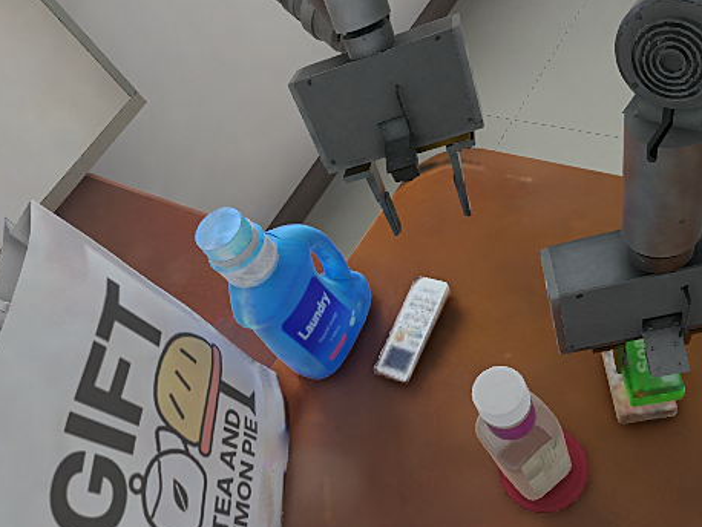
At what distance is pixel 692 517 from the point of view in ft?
1.43

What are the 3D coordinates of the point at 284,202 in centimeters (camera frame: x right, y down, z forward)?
(-19.7, -17.3, 198.0)

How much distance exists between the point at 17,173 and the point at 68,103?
169mm

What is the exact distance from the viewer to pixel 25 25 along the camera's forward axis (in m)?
1.19

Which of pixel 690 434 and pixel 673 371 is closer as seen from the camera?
pixel 673 371

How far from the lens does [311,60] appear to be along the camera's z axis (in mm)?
1936

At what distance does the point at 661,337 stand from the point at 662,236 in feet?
0.37

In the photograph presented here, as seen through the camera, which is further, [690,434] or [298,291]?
[298,291]

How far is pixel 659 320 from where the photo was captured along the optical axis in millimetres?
372

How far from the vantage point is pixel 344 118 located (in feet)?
1.73

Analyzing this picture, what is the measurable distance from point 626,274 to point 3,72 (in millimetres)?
1186

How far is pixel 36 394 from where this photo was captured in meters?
0.42

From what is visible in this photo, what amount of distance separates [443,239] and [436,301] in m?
0.11

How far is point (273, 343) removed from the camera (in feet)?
2.08

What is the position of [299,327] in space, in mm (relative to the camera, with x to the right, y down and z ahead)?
(-50, 76, 619)

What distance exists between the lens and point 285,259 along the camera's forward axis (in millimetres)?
597

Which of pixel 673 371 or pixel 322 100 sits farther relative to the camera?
pixel 322 100
